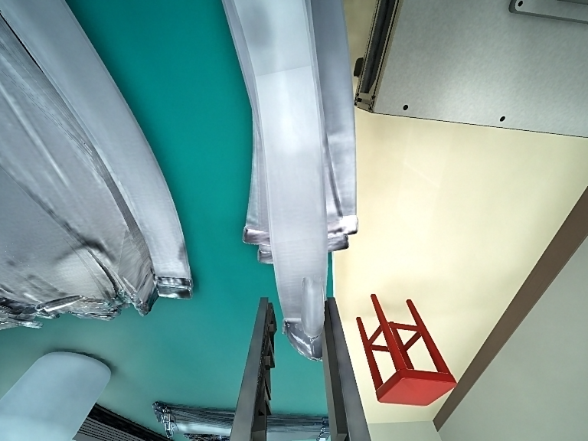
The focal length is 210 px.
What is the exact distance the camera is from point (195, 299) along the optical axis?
16.8cm

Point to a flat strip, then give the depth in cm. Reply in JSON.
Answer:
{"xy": [132, 151], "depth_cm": 10.1}

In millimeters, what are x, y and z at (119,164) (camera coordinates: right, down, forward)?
(-84, -27, 104)

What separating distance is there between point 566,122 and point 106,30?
725 mm

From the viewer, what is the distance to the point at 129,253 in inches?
4.81

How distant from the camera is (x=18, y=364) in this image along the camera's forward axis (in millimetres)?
223

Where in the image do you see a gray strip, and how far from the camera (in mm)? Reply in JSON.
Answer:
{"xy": [235, 33], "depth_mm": 75}

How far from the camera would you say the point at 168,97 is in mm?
94

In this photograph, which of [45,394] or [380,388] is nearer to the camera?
[45,394]

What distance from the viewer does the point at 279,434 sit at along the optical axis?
0.957 feet

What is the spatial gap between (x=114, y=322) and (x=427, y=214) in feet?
3.84

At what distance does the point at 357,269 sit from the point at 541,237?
3.113ft

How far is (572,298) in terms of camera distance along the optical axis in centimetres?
106.5

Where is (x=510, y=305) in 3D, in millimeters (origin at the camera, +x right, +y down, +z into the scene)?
(1411, 557, 1400)

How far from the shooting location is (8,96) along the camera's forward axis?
81mm

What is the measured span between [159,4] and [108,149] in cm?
6.3

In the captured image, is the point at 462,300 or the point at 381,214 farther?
the point at 462,300

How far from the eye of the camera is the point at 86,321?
0.18 meters

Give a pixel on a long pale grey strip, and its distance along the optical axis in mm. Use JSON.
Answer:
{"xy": [277, 66], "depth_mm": 78}

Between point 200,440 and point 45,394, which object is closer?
point 45,394
